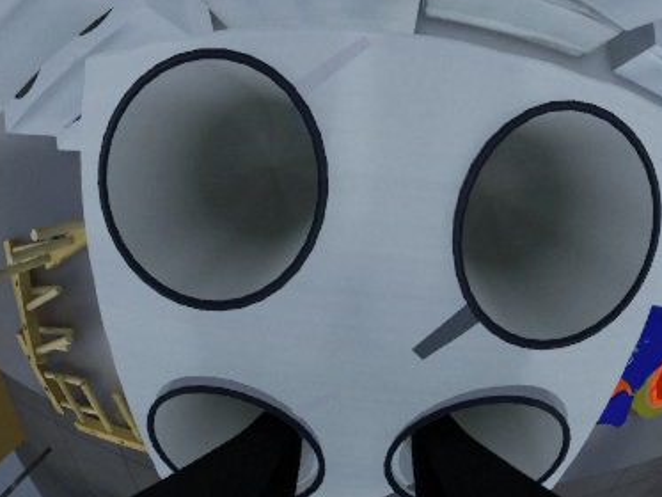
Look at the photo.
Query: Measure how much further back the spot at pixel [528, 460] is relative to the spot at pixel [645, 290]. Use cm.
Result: 2.3
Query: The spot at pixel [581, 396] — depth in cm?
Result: 6.7
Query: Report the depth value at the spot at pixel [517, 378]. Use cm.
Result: 6.7
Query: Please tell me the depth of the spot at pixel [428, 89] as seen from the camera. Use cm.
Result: 5.3
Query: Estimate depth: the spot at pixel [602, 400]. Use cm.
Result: 6.7
